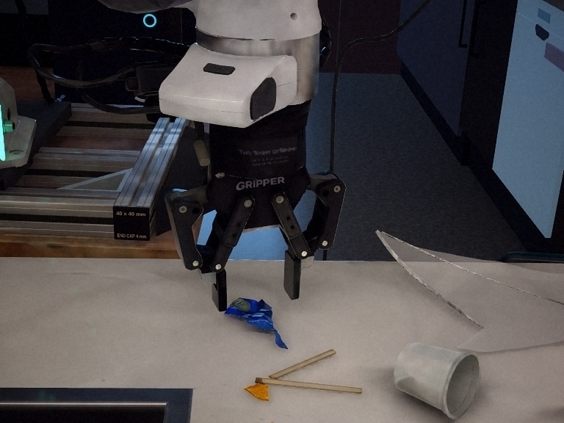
Question: How far apart are the small cup located at column 452, row 389 and the wooden stirrer located at column 344, row 390 in real space, point to point? Report lengths in centimeters. Reply in plain English.
Answer: Best guess: 7.8 cm.

Question: How far apart are the clear plastic packaging located at column 526, row 294 and pixel column 511, row 374 in real space, point to point? Report lengths in centimeters. Reply in plain English.
Answer: Best guess: 11.0 cm.

Question: How far apart are pixel column 393, row 380 and pixel column 286, row 363 in real space, point to point? Report lengths in centimeters. Reply in plain English.
Answer: Best guess: 8.2 cm.

Question: How far apart are pixel column 399, row 363 and pixel column 471, row 369 in real space, point to point? Report lengths in centimeters. Reply in plain English.
Answer: Best guess: 5.3 cm.

Question: How far apart are pixel column 253, row 289 and pixel column 0, row 308 in real space, point to point? Report lengths in centimeters. Reply in plain English.
Answer: Best guess: 21.5 cm.

